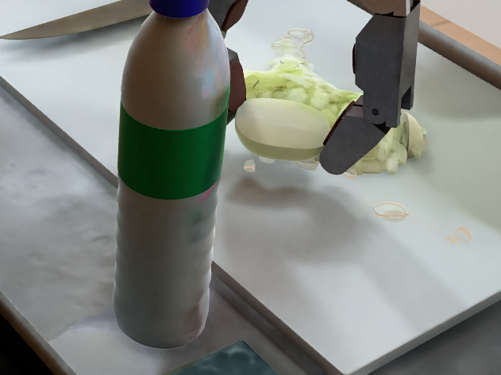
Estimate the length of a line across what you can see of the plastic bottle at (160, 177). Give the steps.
True size ≈ 5.4 cm
Edges: (117, 175), (219, 180)
Apparent size = √((219 - 117)² + (180 - 175)²) = 102 px
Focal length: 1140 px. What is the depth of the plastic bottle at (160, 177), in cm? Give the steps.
Distance = focal length × true size / apparent size = 1140 × 5.4 / 102 = 60.4 cm
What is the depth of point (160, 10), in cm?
55.0
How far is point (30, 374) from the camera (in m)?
0.592
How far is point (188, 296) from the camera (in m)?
0.623
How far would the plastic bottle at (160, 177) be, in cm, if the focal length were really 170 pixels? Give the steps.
Distance = focal length × true size / apparent size = 170 × 5.4 / 102 = 9.0 cm
